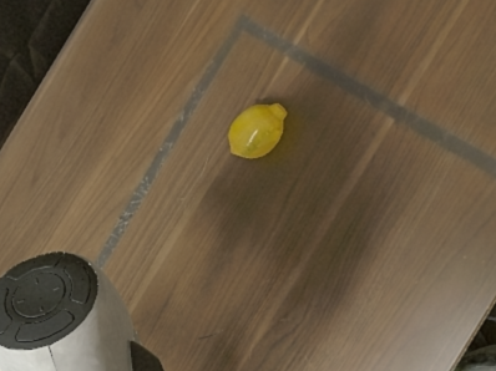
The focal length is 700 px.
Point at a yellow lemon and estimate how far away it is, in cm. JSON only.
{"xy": [262, 127], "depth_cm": 88.7}
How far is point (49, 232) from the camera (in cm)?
103.4
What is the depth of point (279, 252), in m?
0.903
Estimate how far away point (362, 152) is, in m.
0.891
